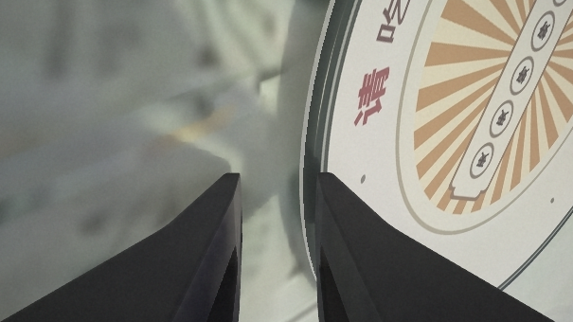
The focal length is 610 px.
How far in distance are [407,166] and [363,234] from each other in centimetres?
7.7

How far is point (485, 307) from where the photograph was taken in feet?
0.191

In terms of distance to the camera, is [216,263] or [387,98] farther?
[387,98]

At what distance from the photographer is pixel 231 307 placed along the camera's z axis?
0.337 feet

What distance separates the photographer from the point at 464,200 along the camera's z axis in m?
0.182

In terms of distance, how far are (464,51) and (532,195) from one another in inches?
3.47

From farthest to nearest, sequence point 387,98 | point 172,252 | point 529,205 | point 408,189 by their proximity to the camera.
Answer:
point 529,205 → point 408,189 → point 387,98 → point 172,252

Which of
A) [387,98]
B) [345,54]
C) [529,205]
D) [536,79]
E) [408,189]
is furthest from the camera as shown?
[529,205]

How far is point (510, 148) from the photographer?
0.617 ft

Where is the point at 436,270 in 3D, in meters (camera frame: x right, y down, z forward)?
(0.016, 0.012, 0.067)

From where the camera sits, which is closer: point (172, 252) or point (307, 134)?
point (172, 252)

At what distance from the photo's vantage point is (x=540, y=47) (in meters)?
0.173

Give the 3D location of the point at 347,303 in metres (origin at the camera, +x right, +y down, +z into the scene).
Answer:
(0.008, 0.018, 0.077)

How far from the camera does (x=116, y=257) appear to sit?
0.232ft

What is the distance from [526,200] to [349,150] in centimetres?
11.4

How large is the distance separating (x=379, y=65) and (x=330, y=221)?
0.143 ft

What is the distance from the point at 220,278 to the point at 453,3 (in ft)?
0.281

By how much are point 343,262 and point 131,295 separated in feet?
0.096

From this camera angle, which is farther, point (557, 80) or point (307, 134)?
point (557, 80)

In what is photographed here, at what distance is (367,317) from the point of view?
6.3 centimetres

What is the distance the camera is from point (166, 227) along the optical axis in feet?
0.268

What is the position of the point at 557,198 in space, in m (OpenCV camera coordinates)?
(0.099, 0.014, 0.223)

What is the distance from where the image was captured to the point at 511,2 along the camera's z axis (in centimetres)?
15.3
